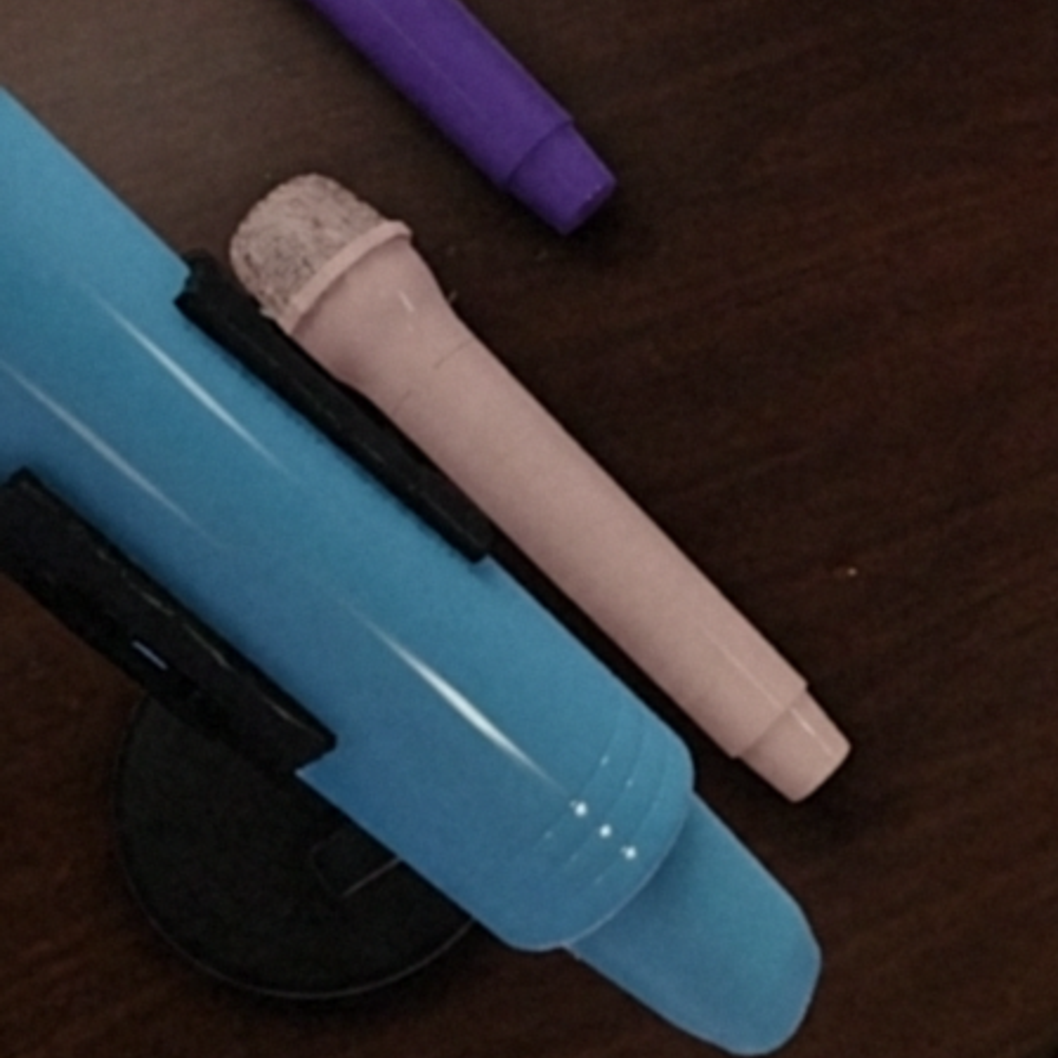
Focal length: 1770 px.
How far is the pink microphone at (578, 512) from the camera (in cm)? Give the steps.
Real size ≈ 23.3 cm
Endpoints: (264, 198), (835, 769)
Size in pixels = √((835 - 264)² + (769 - 198)²) = 808 px
Depth = focal length · real size / size in pixels = 1770 · 23.3 / 808 = 51.0 cm
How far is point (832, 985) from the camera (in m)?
0.532
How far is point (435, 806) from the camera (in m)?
0.194
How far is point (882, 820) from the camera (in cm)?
54.7
